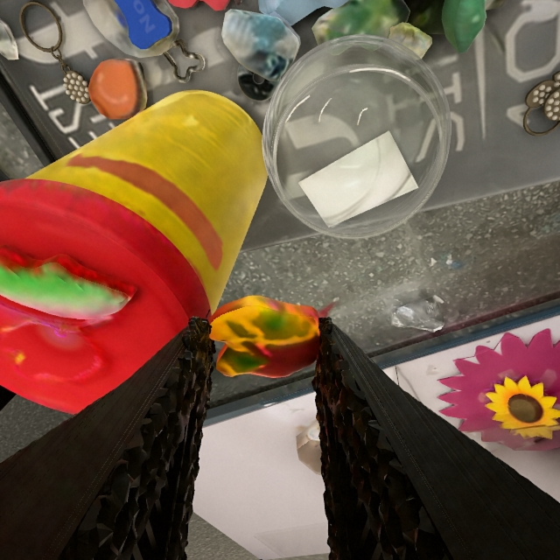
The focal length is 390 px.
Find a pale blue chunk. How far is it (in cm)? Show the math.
Location: (241, 28)
Endpoints: (223, 22), (293, 59)
Apparent span = √((293 − 223)² + (59 − 22)²) = 79 px
True span ≈ 3.7 cm
Distance = focal length × true span / apparent span = 390 × 3.7 / 79 = 18.3 cm
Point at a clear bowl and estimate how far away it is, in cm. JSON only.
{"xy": [382, 132], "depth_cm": 22.1}
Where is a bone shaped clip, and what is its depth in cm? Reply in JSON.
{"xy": [199, 57], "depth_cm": 21.1}
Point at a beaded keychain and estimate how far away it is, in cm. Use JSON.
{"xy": [80, 92], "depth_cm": 22.8}
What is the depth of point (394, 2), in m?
0.167
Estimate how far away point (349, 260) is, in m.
0.716
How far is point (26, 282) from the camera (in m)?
0.097
